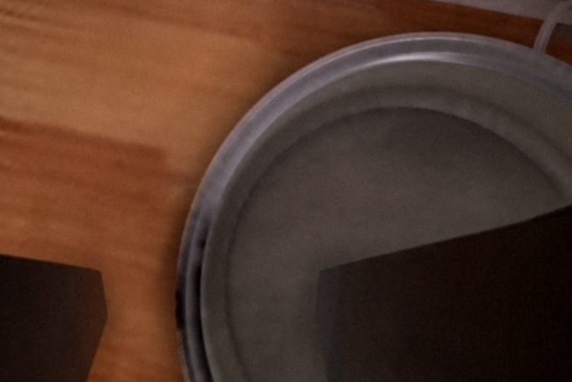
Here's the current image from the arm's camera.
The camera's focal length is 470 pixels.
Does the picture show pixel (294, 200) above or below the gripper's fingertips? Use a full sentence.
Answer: In the picture, pixel (294, 200) is above the gripper's fingertips.
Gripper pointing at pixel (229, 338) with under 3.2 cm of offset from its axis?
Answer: yes
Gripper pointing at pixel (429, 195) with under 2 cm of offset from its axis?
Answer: no
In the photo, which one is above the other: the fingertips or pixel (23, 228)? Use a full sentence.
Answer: Pixel (23, 228) appears above the fingertips in the photo.
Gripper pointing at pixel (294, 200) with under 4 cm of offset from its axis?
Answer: yes
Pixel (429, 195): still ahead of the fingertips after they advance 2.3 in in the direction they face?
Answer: no
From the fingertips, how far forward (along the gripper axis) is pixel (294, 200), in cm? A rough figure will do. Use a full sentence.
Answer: Measured along the approach axis, the fingertips are short of pixel (294, 200) by 3 cm.
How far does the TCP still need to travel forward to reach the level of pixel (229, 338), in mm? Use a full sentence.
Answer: Along the tool axis, pixel (229, 338) sits beyond the tool tip by 8 mm.
